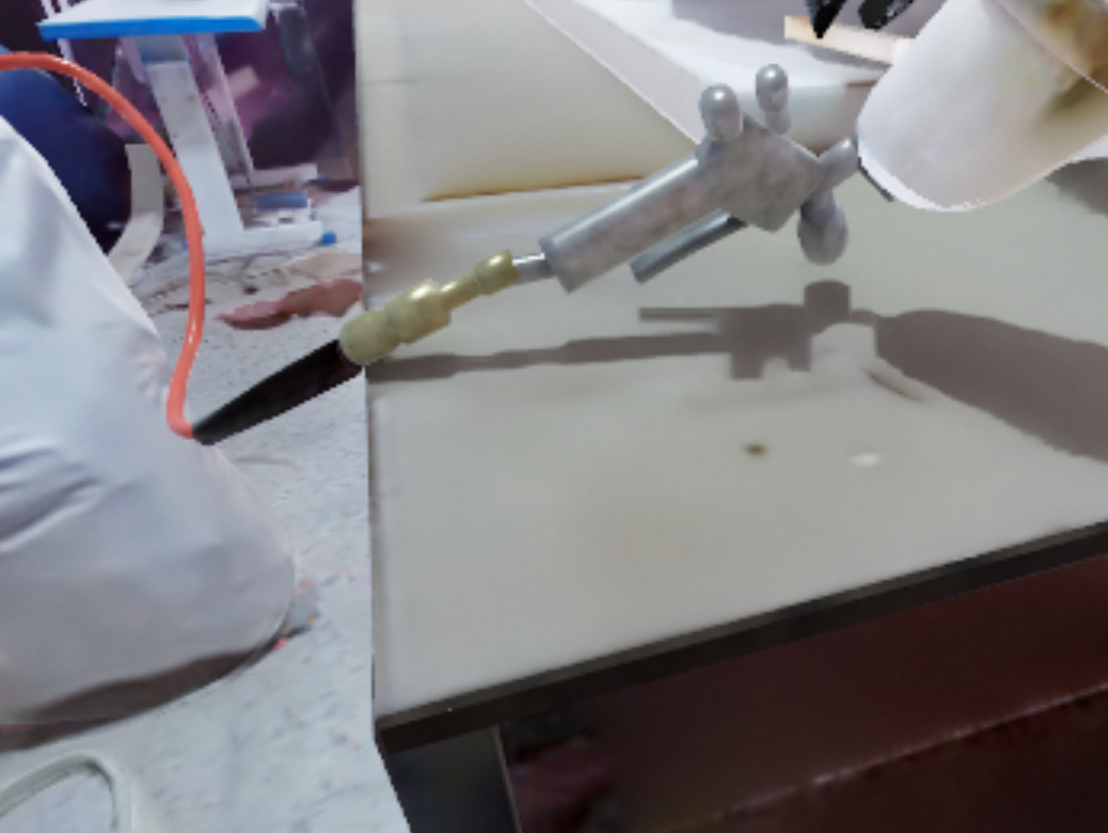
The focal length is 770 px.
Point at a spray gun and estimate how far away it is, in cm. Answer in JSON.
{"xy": [1032, 107], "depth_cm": 26.7}
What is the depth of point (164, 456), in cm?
116.0
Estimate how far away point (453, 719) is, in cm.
20.7
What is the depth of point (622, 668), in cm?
21.7
